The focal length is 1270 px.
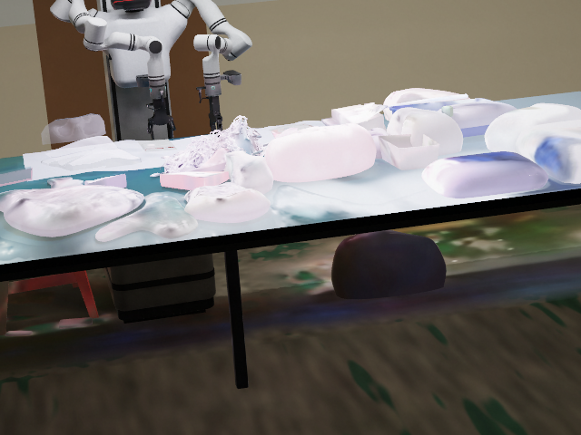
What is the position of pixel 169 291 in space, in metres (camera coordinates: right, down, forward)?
(-0.463, 0.282, 4.859)

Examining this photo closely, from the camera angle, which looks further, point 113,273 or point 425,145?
point 113,273

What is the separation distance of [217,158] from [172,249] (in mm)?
733

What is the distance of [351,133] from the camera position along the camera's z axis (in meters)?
4.055

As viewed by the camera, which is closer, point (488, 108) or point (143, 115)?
point (488, 108)

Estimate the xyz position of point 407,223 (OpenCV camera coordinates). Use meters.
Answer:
(0.340, 0.017, 3.706)

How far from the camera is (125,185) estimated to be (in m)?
4.073

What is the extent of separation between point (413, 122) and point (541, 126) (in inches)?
16.33

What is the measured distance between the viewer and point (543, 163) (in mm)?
3897

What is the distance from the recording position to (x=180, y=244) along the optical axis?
3.518 metres

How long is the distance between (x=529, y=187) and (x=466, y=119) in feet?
2.119

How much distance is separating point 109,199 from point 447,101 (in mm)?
1380

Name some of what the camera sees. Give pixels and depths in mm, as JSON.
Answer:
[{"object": "bagged goods", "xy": [476, 184], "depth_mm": 3710}, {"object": "empty translucent bag", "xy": [152, 217], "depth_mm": 3669}]

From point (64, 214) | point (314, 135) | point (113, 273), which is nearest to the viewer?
point (64, 214)

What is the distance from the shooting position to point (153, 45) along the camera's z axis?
174.12 inches

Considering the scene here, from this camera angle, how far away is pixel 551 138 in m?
3.940

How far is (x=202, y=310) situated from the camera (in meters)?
5.008

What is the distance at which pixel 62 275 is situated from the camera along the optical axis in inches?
195.47
